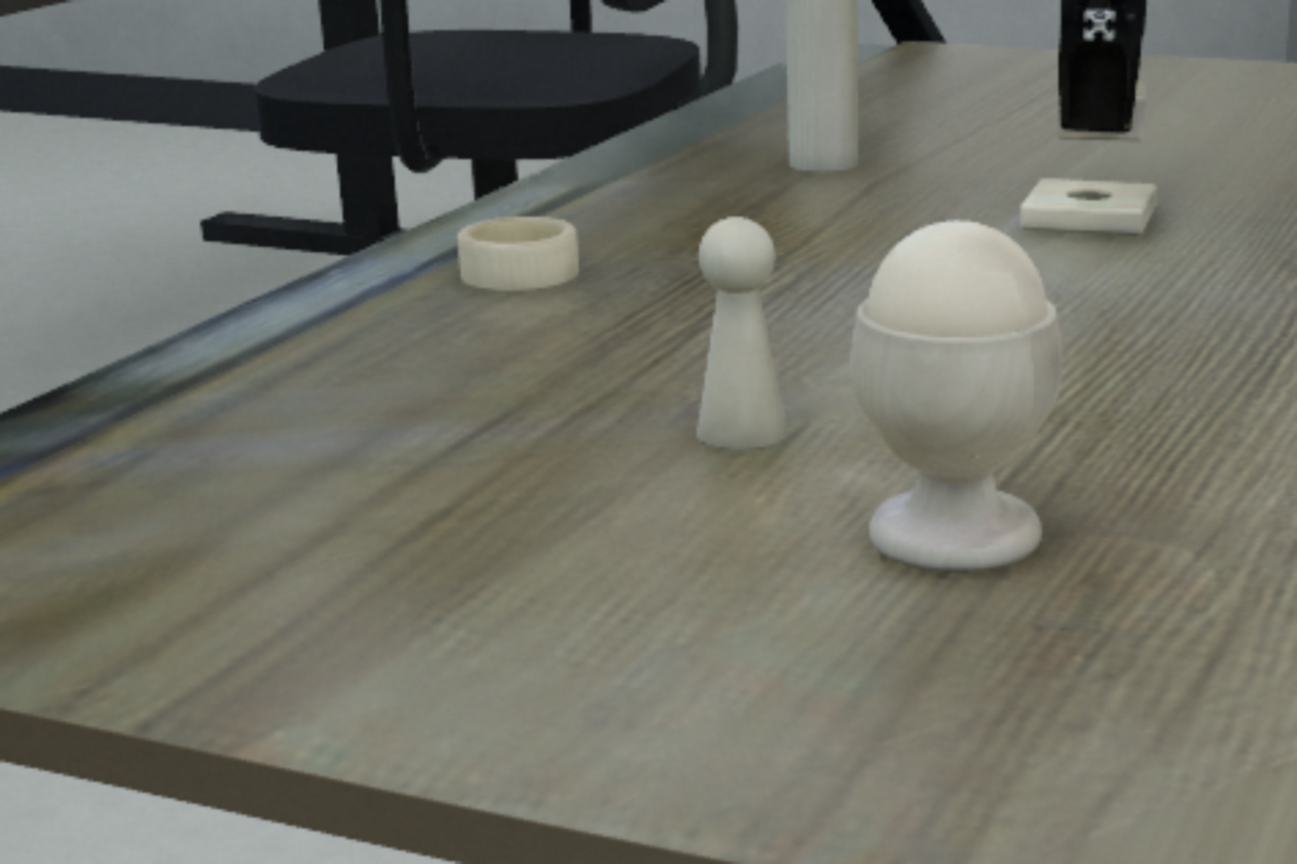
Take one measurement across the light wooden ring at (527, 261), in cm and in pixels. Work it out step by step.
Actual size ≈ 4.0 cm
Opposite edges: (457, 253), (577, 253)
Apparent size = 577 − 457 = 120 px
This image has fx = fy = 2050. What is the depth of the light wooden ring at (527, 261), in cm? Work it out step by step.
Distance = focal length × actual size / apparent size = 2050 × 4.0 / 120 = 68.3 cm
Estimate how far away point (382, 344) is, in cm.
64.0
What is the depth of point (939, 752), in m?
0.399
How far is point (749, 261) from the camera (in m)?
0.534
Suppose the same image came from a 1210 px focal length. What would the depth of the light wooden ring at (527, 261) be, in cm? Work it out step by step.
Distance = focal length × actual size / apparent size = 1210 × 4.0 / 120 = 40.3 cm
